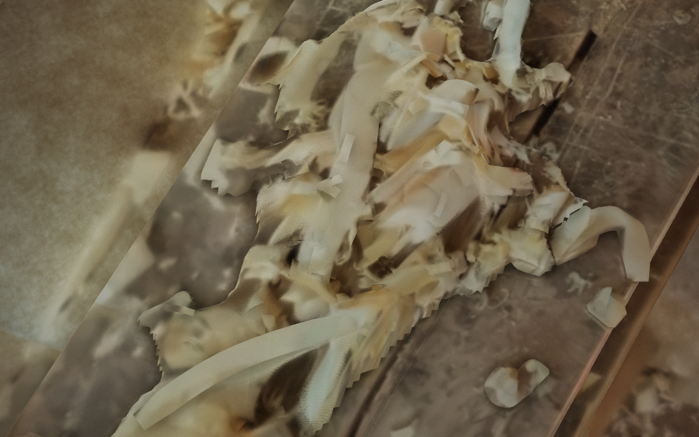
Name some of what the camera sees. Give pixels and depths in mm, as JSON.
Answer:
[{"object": "wood shavings", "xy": [366, 146], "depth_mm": 1557}]

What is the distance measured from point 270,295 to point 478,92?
0.263 meters

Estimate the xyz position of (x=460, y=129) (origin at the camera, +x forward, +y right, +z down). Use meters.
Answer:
(1.534, 0.099, -0.079)

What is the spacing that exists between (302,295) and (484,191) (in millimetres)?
187

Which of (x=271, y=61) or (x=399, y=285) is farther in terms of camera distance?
(x=271, y=61)

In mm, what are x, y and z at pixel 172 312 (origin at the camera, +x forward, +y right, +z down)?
(1521, -157, 83)

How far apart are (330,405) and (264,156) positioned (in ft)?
0.789

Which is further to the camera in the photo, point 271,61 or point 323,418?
point 271,61

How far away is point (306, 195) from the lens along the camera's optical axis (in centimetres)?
153.3

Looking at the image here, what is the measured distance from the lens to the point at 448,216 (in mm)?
1525

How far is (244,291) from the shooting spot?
4.990 ft

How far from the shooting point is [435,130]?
60.68 inches

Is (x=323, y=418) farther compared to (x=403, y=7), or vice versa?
(x=403, y=7)

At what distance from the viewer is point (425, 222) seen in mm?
1520

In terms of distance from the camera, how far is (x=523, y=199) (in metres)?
1.552

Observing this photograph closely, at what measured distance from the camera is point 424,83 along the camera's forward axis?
1566mm

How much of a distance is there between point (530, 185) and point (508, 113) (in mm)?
75

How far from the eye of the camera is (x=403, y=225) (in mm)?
1525
